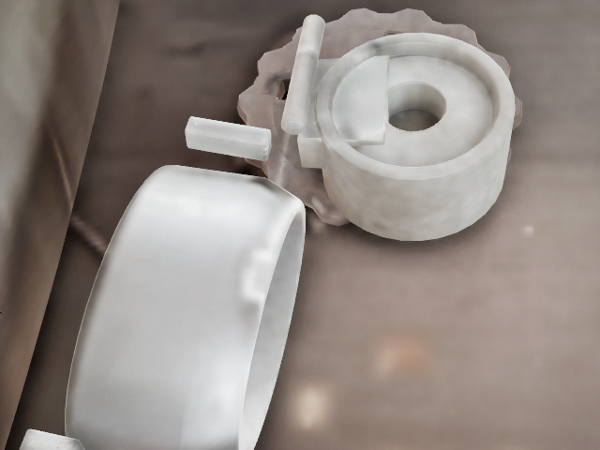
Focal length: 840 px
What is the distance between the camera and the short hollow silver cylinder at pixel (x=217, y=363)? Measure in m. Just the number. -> 0.166
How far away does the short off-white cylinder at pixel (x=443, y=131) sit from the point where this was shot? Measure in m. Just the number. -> 0.206
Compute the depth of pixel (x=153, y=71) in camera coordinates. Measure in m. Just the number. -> 0.273
